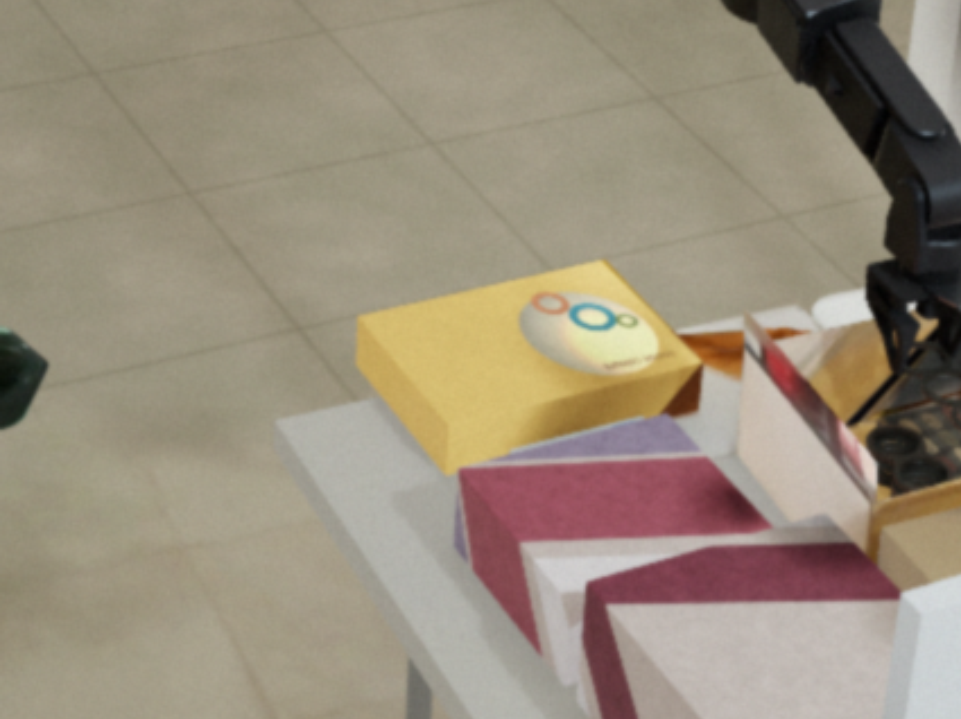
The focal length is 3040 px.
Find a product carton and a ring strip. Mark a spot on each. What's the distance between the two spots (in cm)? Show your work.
Product carton: pixel (591, 559), depth: about 254.4 cm
Ring strip: pixel (953, 403), depth: about 270.4 cm
Difference in the image plane: about 33.7 cm
Depth difference = 270.4 - 254.4 = 16.0 cm
Straight-line distance = sqrt(difference in the image plane^2 + depth difference^2) = sqrt(33.7^2 + 16.0^2) = 37.3 cm
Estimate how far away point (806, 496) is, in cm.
271.5
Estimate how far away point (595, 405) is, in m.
2.82
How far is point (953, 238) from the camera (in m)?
2.69
